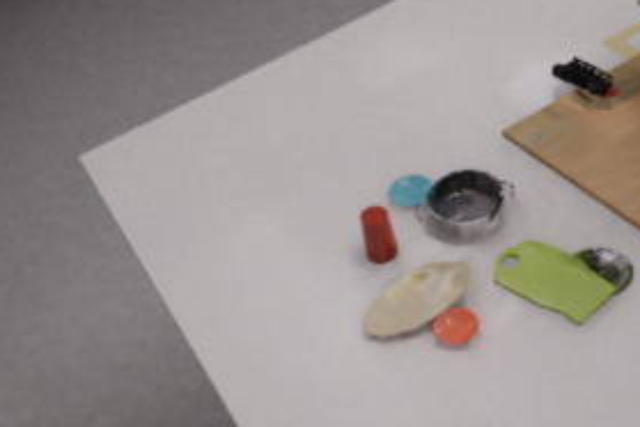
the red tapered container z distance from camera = 1.30 m.
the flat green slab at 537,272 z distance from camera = 1.28 m.
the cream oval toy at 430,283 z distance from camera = 1.30 m.
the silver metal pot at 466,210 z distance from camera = 1.38 m.
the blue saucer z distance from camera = 1.42 m.
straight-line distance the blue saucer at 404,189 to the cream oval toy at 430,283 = 0.18 m.
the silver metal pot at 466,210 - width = 0.10 m.
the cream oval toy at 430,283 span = 0.15 m.
